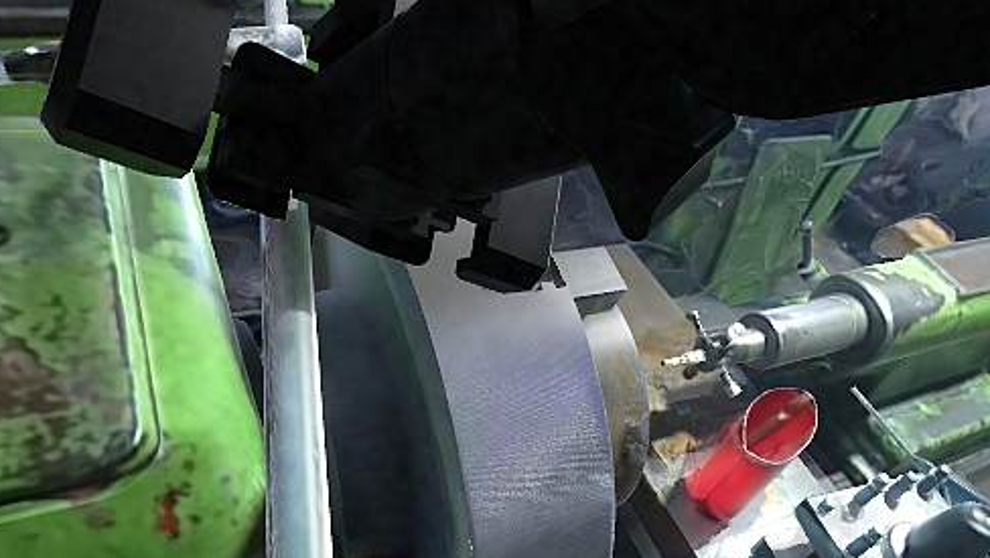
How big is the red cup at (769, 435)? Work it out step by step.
Actual size ≈ 16.4 cm
Edges: (699, 513), (807, 393)
Apparent size = sqrt((807 - 699)^2 + (513 - 393)^2) = 161 px
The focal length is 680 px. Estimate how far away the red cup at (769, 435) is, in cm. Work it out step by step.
Distance from the camera = focal length * actual size / apparent size = 680 * 16.4 / 161 = 69.3 cm
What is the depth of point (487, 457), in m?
0.36
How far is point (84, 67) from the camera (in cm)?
18.2
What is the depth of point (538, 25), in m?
0.14
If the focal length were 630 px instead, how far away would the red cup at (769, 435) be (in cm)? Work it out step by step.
Distance from the camera = focal length * actual size / apparent size = 630 * 16.4 / 161 = 64.2 cm
